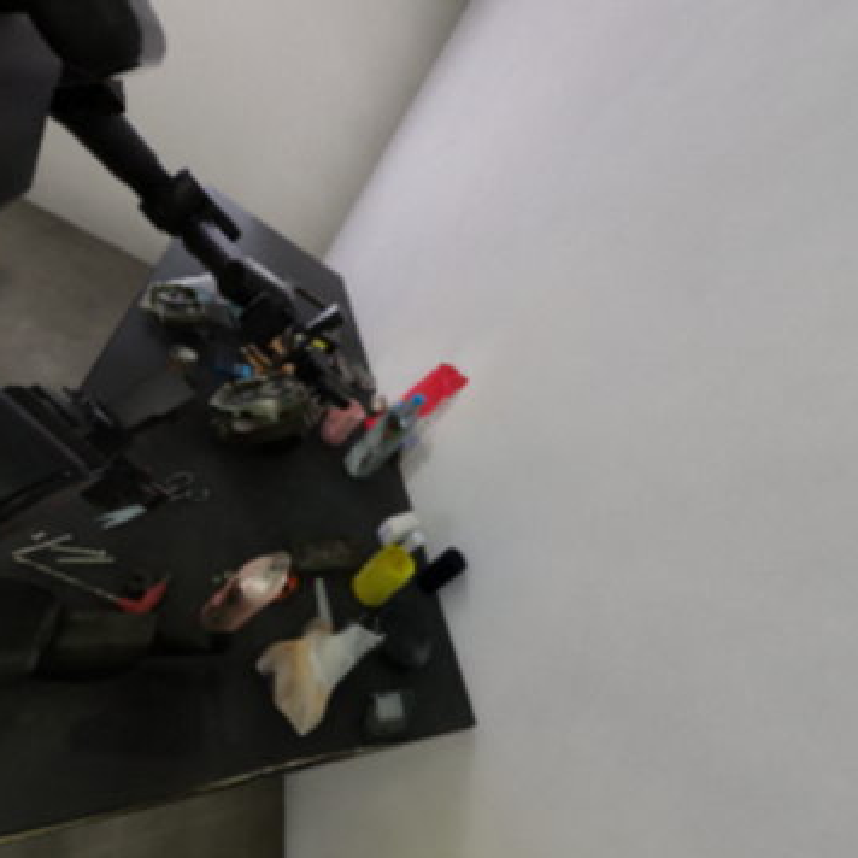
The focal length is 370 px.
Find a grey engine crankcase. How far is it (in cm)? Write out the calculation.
Position in the image: (278, 432)
Edge pixels: (266, 376), (276, 457)
Size in the image = sqrt((276 - 266)^2 + (457 - 376)^2) = 82 px
True size ≈ 18.2 cm
Depth = focal length * true size / size in the image = 370 * 18.2 / 82 = 82.1 cm
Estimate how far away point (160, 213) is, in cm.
72.5
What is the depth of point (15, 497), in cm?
22.3
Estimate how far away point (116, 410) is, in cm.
37.6
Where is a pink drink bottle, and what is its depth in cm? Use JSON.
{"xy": [234, 598], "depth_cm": 49.1}
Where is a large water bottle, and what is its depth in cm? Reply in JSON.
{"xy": [396, 430], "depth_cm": 94.6}
